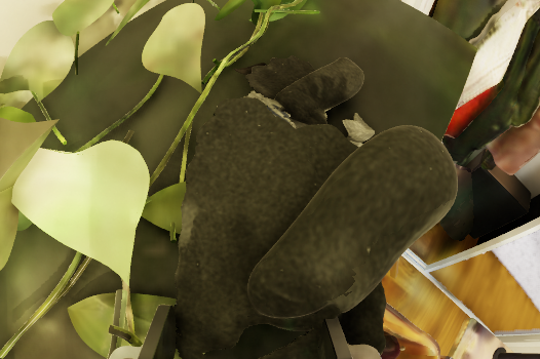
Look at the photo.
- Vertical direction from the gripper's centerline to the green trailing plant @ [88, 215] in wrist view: Up
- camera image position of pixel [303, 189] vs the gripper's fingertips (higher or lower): Higher
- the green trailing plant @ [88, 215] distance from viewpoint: 5.5 inches
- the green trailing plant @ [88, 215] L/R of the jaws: Left
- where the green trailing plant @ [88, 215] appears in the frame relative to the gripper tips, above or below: Above
